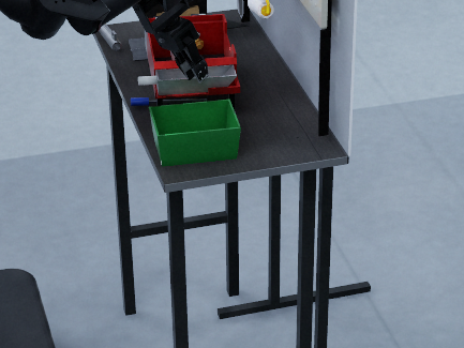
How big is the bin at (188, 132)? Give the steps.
Real size ≈ 18.1 cm
Opposite edges: (154, 136), (240, 127)
Size in the image = √((240 − 154)² + (136 − 127)²) = 86 px
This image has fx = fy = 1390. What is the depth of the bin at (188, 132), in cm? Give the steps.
Distance = focal length × real size / size in the image = 1390 × 18.1 / 86 = 292.5 cm
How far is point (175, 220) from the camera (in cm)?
299.1
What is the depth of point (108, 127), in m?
4.731
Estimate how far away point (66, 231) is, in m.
4.218
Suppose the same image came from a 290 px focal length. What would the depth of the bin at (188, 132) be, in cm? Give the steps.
Distance = focal length × real size / size in the image = 290 × 18.1 / 86 = 61.0 cm
